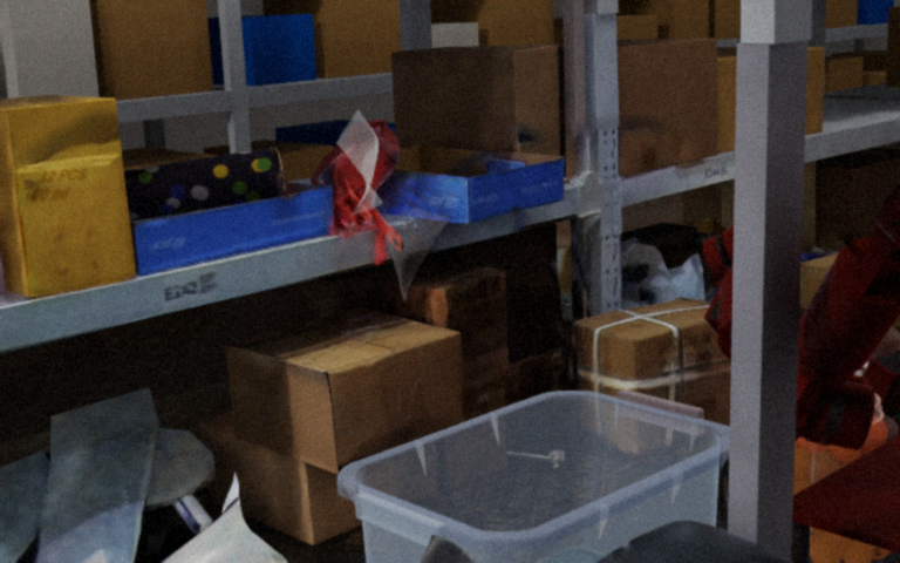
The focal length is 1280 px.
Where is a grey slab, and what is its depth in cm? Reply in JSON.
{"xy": [102, 496], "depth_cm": 168.4}
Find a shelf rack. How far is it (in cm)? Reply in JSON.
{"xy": [594, 153], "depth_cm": 213.8}
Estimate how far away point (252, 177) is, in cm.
166.6
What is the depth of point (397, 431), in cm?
176.2
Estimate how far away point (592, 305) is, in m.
2.209
